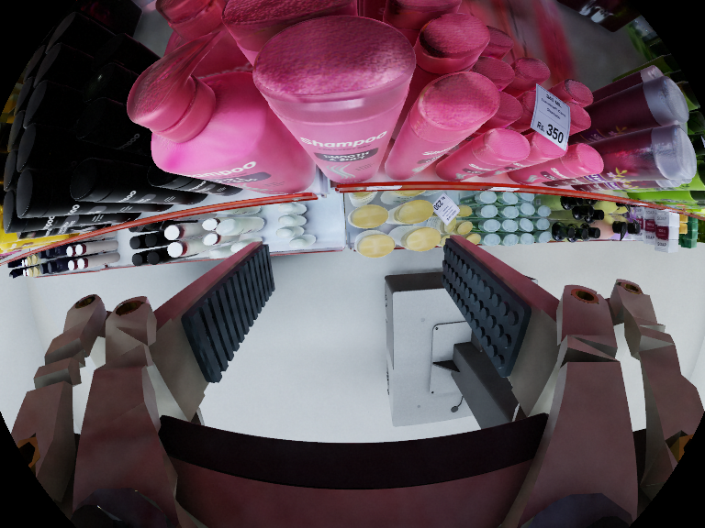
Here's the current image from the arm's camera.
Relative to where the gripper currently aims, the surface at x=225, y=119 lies 67 millimeters left and 65 millimeters up.
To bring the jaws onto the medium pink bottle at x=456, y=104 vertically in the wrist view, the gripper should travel 72 millimeters up.
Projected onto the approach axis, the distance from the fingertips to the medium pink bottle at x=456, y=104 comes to 31 millimeters.
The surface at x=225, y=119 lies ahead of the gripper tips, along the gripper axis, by 27 millimeters.
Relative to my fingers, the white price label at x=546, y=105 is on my right.
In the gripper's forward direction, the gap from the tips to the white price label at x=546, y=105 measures 82 millimeters.
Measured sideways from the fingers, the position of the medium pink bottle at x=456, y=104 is 50 millimeters right.
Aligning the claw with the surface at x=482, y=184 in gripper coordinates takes 140 millimeters right and 27 millimeters up.
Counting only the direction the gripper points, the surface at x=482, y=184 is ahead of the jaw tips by 176 millimeters.
